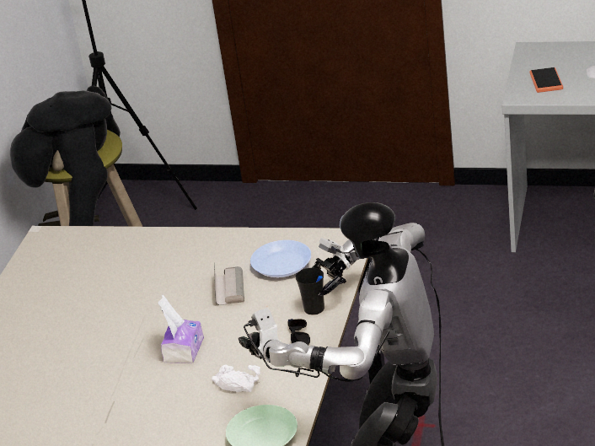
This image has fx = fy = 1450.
[INFO] which nearer the green plate @ <249, 432> or the surface at <586, 256>: the green plate @ <249, 432>
[INFO] real distance the green plate @ <249, 432> to the grey open glasses case @ <238, 281>: 66 cm
[INFO] viewer distance to the blue plate @ <270, 261>: 444 cm
